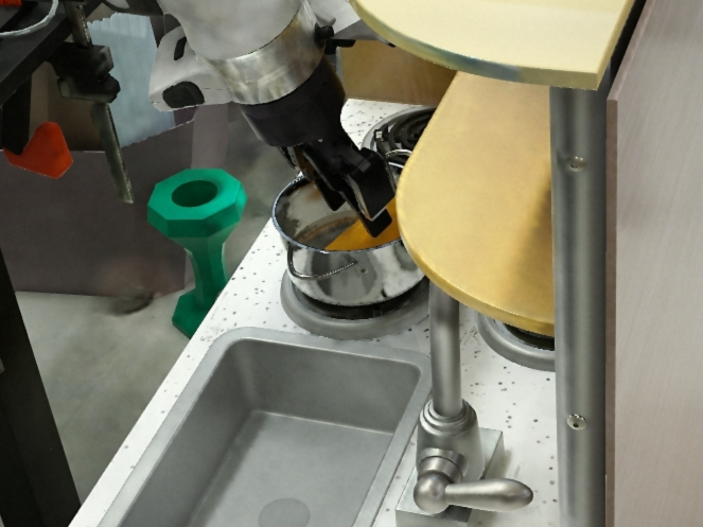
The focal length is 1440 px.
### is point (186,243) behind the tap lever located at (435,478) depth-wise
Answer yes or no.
yes

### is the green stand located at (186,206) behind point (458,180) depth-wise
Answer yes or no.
yes

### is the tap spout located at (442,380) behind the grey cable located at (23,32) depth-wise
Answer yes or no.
no

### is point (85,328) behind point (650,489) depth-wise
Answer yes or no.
yes

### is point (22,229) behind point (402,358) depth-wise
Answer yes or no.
yes

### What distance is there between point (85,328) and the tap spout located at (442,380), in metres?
~1.25 metres

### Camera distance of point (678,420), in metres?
~0.99 metres

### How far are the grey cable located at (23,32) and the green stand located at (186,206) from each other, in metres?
~0.77 metres

